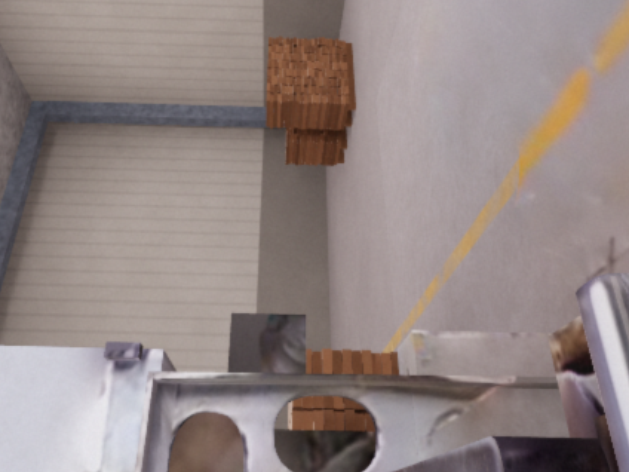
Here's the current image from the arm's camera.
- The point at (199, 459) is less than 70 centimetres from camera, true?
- No
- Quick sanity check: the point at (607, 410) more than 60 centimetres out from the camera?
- No
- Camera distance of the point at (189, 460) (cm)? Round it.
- 116 centimetres
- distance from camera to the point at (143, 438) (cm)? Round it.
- 84 centimetres
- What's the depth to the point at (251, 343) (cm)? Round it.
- 116 centimetres
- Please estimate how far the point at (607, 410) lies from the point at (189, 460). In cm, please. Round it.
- 99 centimetres
